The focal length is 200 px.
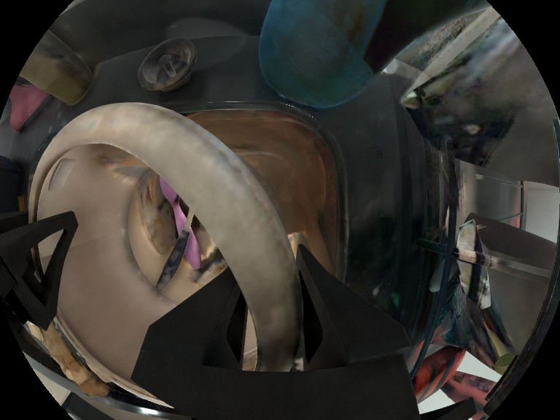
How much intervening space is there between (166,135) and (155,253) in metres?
0.20

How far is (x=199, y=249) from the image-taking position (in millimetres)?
210

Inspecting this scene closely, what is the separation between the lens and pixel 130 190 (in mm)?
190

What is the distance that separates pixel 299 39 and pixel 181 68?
5.53 inches

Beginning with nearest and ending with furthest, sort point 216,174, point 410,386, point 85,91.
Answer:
point 410,386 → point 216,174 → point 85,91

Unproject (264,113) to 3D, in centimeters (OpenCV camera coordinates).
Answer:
(-1.8, -11.1, 21.4)

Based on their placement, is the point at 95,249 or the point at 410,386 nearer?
the point at 410,386

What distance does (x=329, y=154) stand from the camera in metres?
0.24

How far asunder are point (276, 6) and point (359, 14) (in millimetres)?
66

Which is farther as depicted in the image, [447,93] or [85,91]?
[85,91]

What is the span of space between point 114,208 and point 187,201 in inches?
7.58

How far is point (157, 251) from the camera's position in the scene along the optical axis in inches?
8.23

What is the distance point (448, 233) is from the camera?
0.540 feet

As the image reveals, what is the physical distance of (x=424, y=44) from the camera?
0.489ft

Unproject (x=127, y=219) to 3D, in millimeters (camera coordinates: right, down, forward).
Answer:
(-188, 12, 200)

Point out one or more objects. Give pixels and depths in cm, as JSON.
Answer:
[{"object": "fork", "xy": [177, 252], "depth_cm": 19.3}, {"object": "drain strainer", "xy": [165, 72], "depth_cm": 16.2}]

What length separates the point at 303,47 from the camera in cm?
10.9

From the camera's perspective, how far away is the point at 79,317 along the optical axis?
98mm
